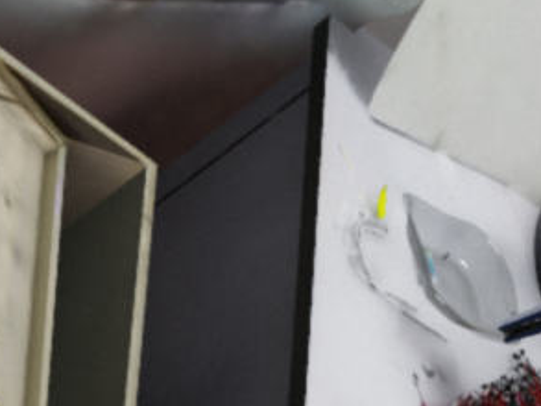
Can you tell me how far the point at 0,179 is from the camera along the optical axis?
3338 millimetres

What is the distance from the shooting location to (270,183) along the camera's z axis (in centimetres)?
370.8

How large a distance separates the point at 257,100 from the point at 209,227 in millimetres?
166

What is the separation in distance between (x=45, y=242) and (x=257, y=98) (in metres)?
0.554

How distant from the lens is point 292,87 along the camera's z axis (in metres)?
3.787

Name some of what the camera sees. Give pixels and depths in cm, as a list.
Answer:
- translucent grey tray (484, 303): 368.7 cm
- wooden tray (10, 231): 331.0 cm

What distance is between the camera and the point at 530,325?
3546 mm

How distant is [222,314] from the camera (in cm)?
362.2

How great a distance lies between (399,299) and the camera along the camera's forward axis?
355.3 centimetres

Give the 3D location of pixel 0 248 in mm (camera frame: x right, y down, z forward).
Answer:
(-250, 42, 3279)

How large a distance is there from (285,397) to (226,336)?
7.05 inches

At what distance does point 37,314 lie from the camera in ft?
10.724

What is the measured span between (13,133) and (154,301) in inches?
16.08

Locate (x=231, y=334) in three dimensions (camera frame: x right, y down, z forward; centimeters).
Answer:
(-3.9, 13.4, 358.3)

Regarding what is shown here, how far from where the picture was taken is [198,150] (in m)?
3.871
